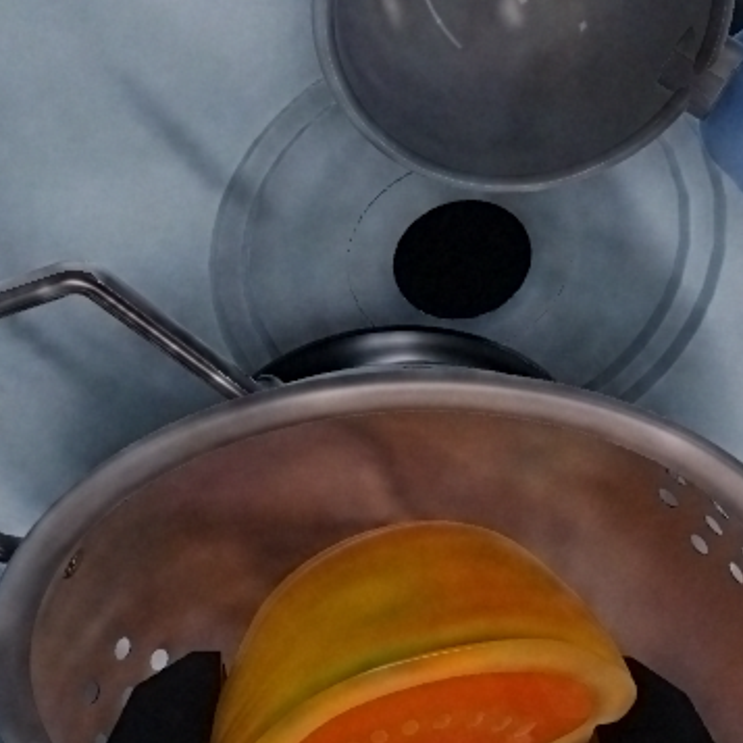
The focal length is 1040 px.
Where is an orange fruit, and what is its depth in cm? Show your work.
Location: (411, 721)
Edges: (218, 700), (634, 700)
Size in the image = 634 - 218 = 416 px
True size ≈ 4.5 cm
Depth = focal length × true size / size in the image = 1040 × 4.5 / 416 = 11.2 cm
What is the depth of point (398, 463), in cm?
14.4
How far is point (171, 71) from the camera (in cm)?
11.8
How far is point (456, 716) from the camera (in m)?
0.108
